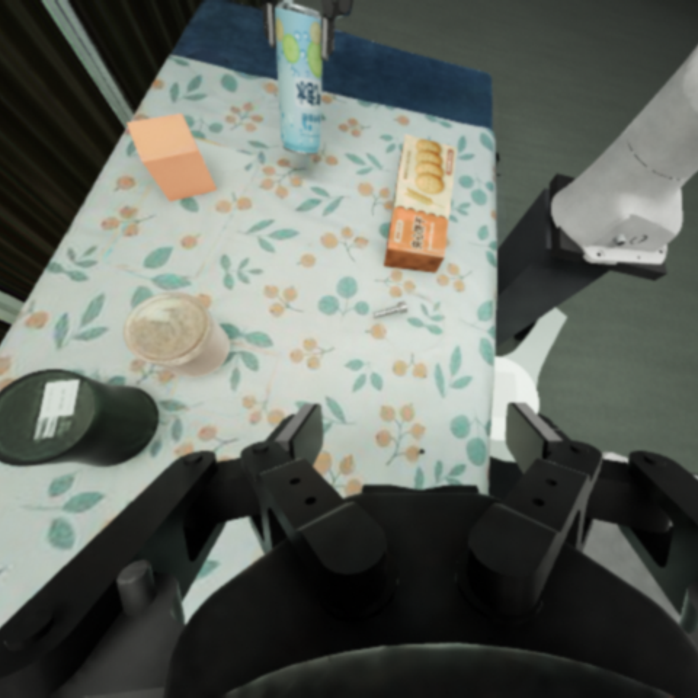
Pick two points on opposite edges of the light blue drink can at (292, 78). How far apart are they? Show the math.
Physical size ≈ 5.4 cm
Opposite edges: (277, 79), (321, 77)
Apparent size = √((321 - 277)² + (79 - 77)²) = 44 px
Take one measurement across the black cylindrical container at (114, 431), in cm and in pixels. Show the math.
Physical size ≈ 8.0 cm
Opposite edges: (69, 371), (69, 462)
Apparent size = 462 - 371 = 91 px
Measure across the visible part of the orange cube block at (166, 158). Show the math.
Physical size ≈ 6.7 cm
Opposite edges: (147, 167), (196, 145)
Apparent size = √((196 - 147)² + (167 - 145)²) = 54 px
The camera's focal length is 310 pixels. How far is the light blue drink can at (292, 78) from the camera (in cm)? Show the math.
Depth = focal length × physical size / apparent size = 310 × 5.4 / 44 = 38.0 cm
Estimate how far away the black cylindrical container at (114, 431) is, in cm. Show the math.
Depth = focal length × physical size / apparent size = 310 × 8.0 / 91 = 27.3 cm
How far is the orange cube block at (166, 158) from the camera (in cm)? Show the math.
Depth = focal length × physical size / apparent size = 310 × 6.7 / 54 = 38.5 cm
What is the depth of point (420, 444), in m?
0.406
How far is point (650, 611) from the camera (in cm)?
5.1
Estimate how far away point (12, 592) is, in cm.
29.9
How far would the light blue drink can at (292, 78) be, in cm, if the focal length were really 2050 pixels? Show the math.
Depth = focal length × physical size / apparent size = 2050 × 5.4 / 44 = 251.6 cm
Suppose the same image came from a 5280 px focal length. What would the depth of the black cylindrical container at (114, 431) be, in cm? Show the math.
Depth = focal length × physical size / apparent size = 5280 × 8.0 / 91 = 464.2 cm
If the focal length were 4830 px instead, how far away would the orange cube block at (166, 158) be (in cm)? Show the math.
Depth = focal length × physical size / apparent size = 4830 × 6.7 / 54 = 599.3 cm
